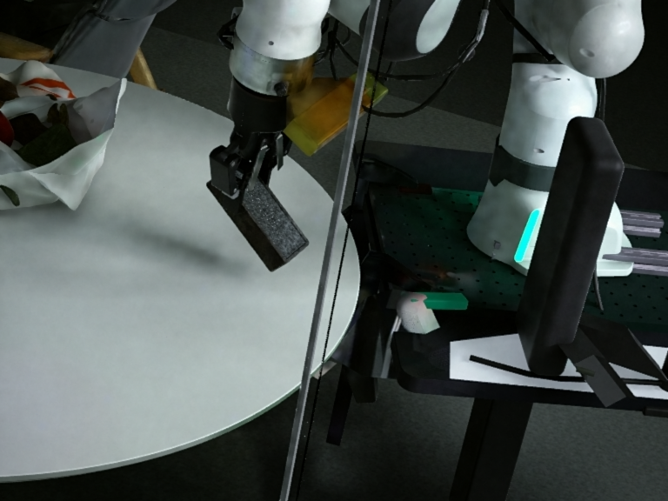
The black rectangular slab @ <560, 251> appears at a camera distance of 163 centimeters.
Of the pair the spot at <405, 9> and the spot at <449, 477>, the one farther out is the spot at <449, 477>.
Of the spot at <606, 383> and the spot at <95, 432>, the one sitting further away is the spot at <606, 383>.
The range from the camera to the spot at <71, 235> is 169 centimeters.
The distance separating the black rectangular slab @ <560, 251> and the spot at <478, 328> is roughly 20 centimeters.
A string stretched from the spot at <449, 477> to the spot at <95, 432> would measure 184 centimeters.
